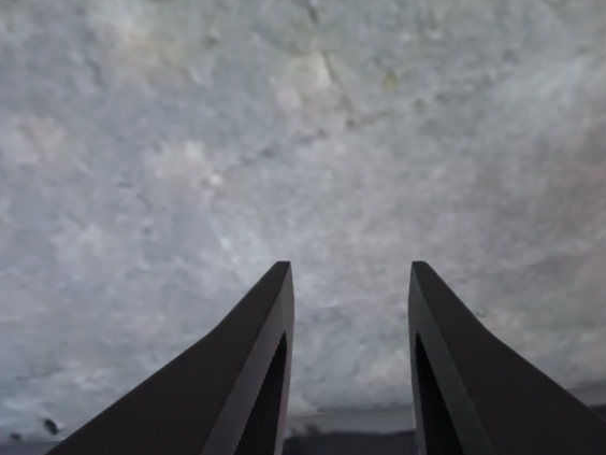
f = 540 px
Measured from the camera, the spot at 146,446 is 6 cm away.
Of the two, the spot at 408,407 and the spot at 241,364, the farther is the spot at 408,407.
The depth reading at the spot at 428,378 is 10 cm.
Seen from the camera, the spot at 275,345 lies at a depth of 9 cm.
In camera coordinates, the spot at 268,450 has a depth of 10 cm.
